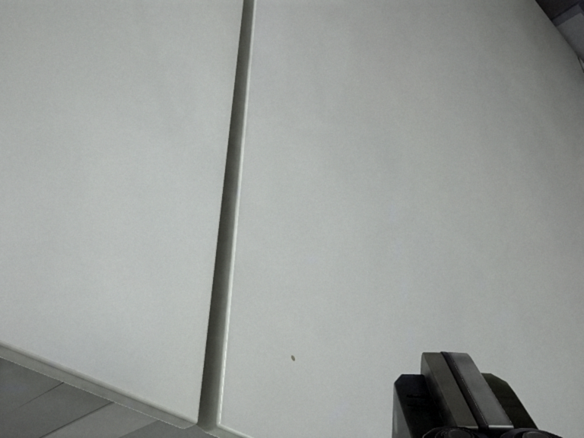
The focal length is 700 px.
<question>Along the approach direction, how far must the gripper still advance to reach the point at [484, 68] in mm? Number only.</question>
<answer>424</answer>
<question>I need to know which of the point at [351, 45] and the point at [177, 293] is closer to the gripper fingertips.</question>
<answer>point at [177, 293]</answer>
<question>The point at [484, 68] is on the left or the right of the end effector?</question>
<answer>right</answer>
